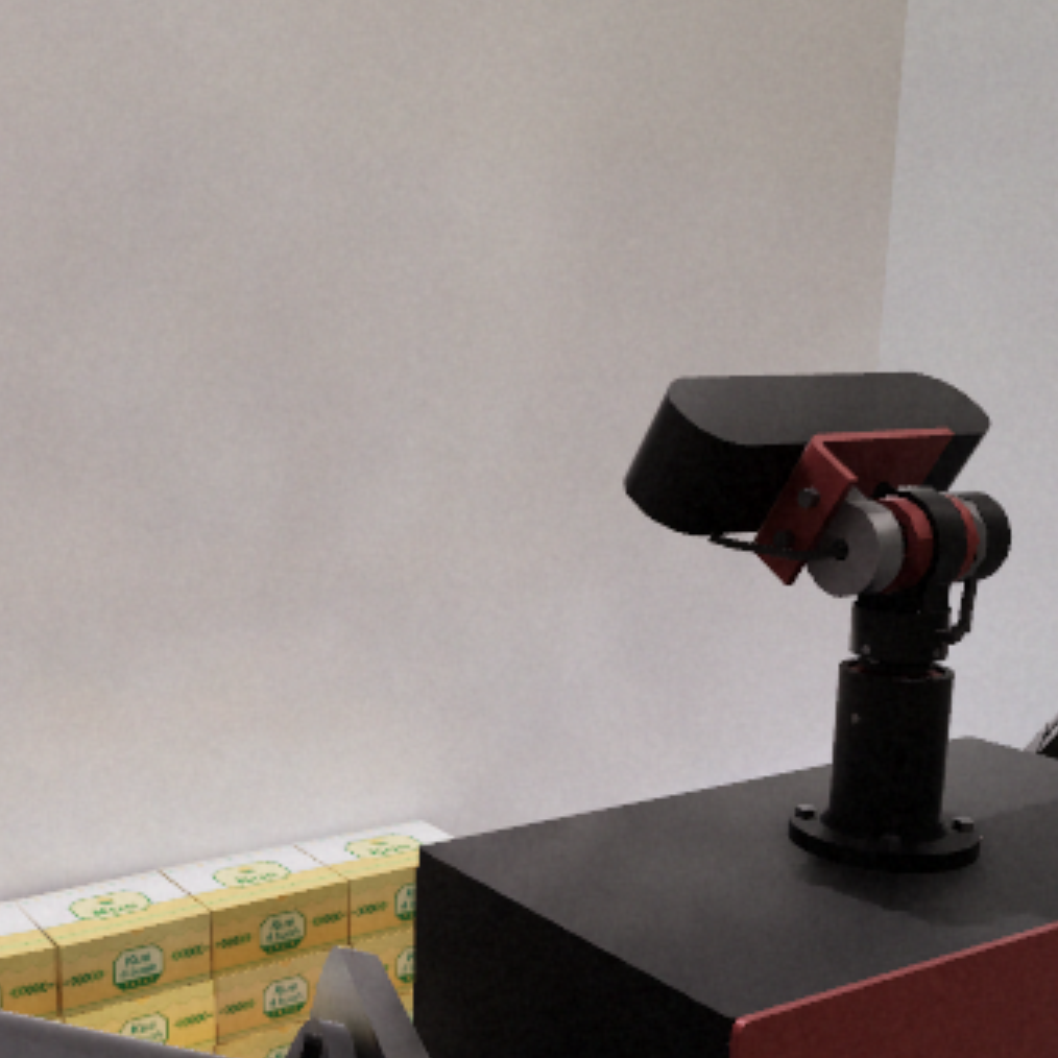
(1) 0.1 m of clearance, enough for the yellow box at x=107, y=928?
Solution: No
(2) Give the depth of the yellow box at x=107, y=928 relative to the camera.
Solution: Seen from the camera, the yellow box at x=107, y=928 lies at a depth of 1.30 m.
